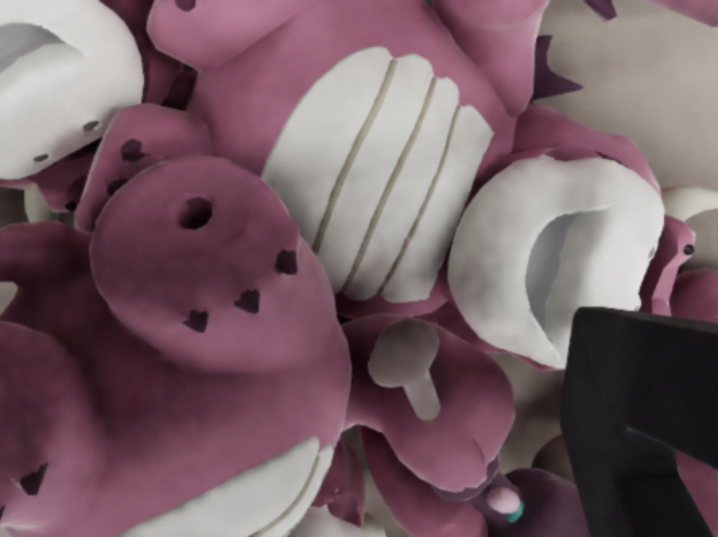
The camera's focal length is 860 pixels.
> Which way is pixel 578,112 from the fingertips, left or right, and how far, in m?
Maybe 0.049 metres to the right.
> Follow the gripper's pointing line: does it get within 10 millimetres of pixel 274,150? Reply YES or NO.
NO
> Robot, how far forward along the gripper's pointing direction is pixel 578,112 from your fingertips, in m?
0.043 metres more.
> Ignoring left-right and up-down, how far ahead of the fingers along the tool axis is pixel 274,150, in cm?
Still 0.7 centimetres.
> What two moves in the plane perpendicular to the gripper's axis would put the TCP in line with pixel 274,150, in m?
The gripper should go 0.005 metres to the right and 0.022 metres up.
